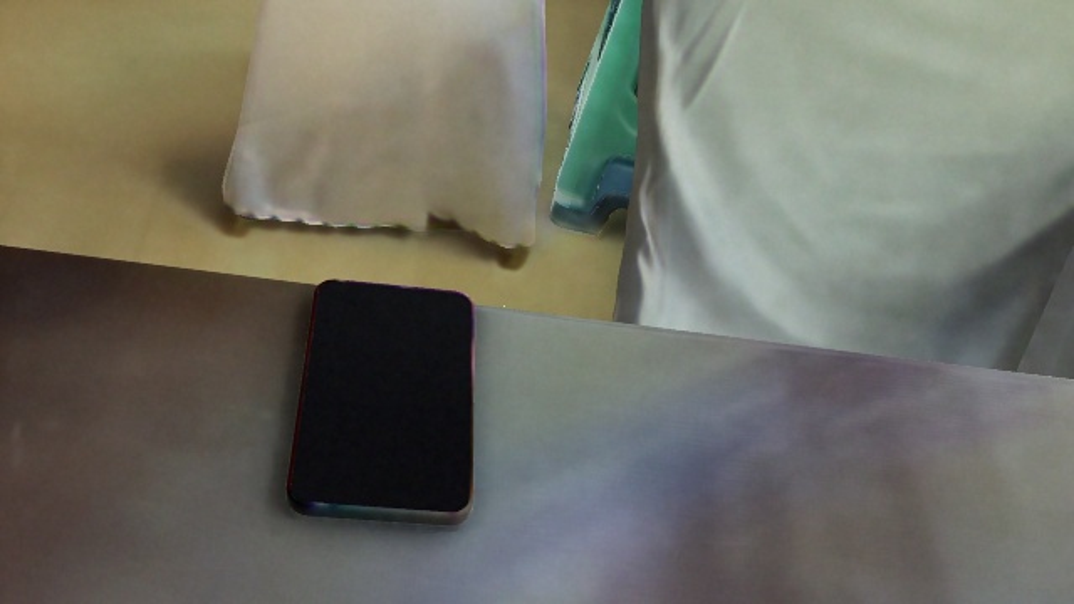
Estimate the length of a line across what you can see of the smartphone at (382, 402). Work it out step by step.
Actual span ≈ 9.0 cm
Edges: (298, 395), (474, 410)
Span in the image = √((474 − 298)² + (410 − 395)²) = 177 px
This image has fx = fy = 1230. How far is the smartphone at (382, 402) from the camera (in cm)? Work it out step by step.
Distance from the camera = focal length × actual span ÷ span in the image = 1230 × 9.0 ÷ 177 = 62.5 cm
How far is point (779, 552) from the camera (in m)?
0.621
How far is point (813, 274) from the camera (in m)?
1.106
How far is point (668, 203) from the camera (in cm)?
105.8
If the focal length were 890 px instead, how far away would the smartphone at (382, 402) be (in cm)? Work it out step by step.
Distance from the camera = focal length × actual span ÷ span in the image = 890 × 9.0 ÷ 177 = 45.3 cm
